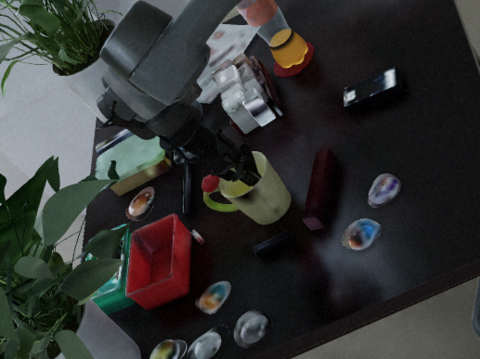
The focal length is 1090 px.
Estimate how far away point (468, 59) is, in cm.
182.9
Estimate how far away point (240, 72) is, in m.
2.025
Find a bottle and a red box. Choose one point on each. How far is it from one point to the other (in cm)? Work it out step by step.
Bottle: pixel (274, 23), depth ≈ 199.6 cm
Red box: pixel (149, 268), depth ≈ 190.9 cm
Difference across the image ≈ 49.0 cm
Depth difference = 199.6 − 190.9 = 8.7 cm
Total distance = √(difference across the image² + depth difference²) = √(49.0² + 8.7²) = 49.8 cm
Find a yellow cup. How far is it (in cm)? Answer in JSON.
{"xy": [276, 198], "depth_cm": 179.5}
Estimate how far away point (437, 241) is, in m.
1.605
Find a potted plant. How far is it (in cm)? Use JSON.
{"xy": [64, 314], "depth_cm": 168.0}
